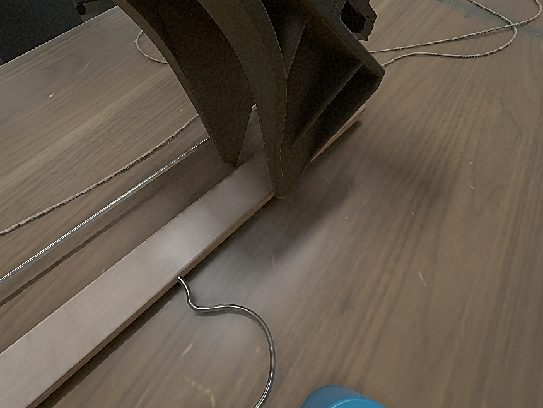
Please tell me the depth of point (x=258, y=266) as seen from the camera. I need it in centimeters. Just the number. 15.6
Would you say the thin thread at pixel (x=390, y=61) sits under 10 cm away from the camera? no
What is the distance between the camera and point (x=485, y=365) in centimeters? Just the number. 13.9
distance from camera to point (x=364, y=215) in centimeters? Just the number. 17.5
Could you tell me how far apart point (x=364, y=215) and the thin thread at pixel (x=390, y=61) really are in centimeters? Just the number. 16.5
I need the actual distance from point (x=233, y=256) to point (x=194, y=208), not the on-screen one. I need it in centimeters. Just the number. 3.7
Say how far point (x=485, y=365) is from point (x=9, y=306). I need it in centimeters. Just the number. 25.2
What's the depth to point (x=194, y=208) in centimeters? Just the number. 15.2
